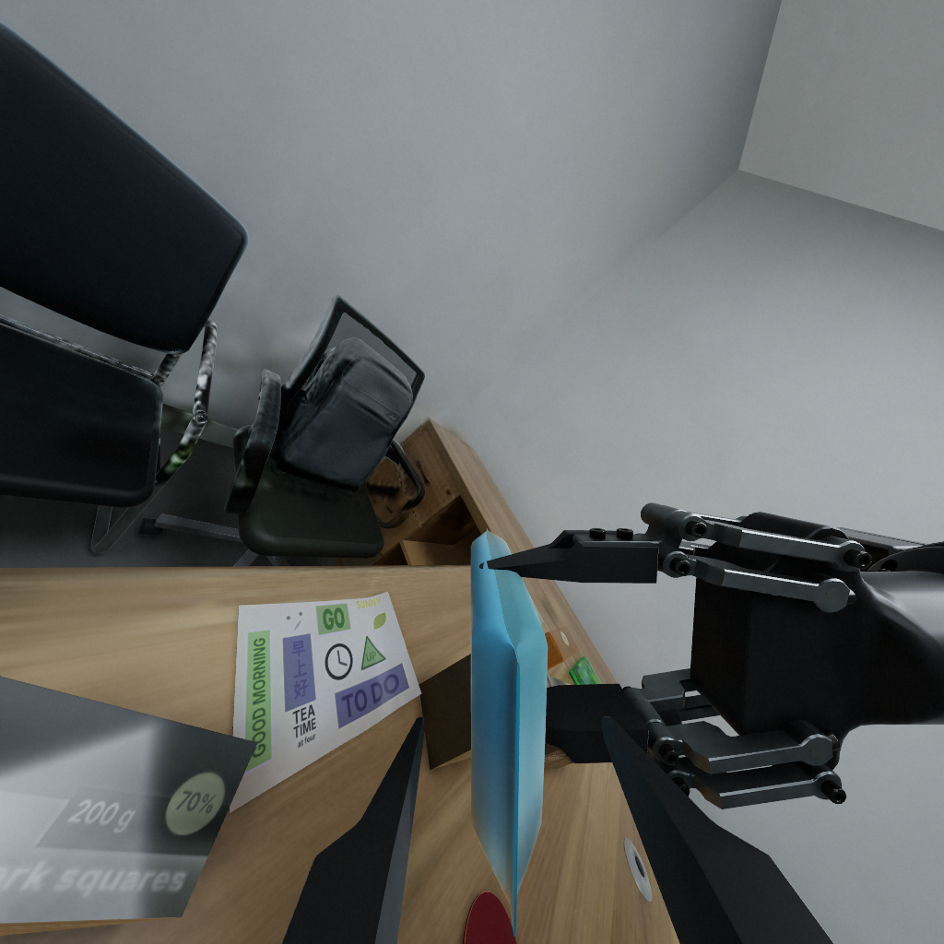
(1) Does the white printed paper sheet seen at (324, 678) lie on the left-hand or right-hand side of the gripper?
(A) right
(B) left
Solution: B
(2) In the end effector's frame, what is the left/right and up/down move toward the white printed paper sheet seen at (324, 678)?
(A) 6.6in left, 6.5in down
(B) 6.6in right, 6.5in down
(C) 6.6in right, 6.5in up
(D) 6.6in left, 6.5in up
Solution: A
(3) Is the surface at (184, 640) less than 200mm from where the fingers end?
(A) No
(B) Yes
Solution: A
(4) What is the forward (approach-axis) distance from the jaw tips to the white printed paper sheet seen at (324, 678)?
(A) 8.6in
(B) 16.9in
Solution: A
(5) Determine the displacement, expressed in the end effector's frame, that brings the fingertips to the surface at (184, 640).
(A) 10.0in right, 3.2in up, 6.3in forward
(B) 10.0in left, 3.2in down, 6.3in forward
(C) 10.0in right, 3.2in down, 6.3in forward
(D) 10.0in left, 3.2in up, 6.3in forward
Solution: B
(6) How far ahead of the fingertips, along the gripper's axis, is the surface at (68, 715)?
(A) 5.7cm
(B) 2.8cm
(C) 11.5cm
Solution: A
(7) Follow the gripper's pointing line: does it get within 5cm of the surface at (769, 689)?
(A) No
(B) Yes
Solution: A
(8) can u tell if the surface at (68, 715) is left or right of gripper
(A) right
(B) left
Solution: B
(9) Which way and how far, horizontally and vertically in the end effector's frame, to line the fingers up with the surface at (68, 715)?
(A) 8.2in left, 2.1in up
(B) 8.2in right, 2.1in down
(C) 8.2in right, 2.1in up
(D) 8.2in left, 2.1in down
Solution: D
